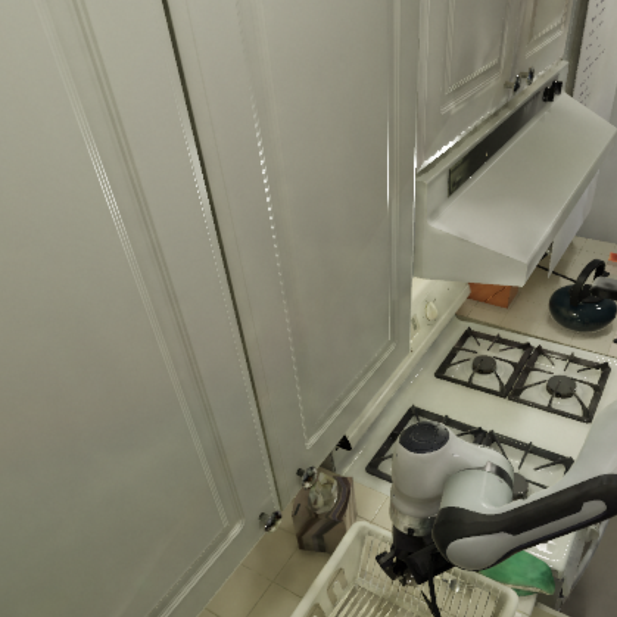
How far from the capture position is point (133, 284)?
0.406m

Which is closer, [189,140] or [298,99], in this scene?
[189,140]

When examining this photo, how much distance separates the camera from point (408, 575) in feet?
2.981

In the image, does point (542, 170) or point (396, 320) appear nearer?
point (396, 320)

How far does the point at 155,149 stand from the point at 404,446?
49.9 cm

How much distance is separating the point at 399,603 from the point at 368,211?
761 mm

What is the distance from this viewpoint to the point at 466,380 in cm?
156.5

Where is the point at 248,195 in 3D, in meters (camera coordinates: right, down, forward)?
(-0.048, -0.092, 0.483)

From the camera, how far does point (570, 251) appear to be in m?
2.053

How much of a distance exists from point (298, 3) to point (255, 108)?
92 millimetres

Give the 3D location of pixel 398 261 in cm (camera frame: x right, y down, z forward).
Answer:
(13.1, -6.3, 77.9)

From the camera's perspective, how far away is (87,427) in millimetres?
400

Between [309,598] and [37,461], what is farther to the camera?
[309,598]

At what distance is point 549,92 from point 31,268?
3.670 feet

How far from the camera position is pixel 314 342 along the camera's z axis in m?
0.636

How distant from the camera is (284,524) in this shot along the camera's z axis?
46.51 inches

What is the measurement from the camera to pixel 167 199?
1.359 feet
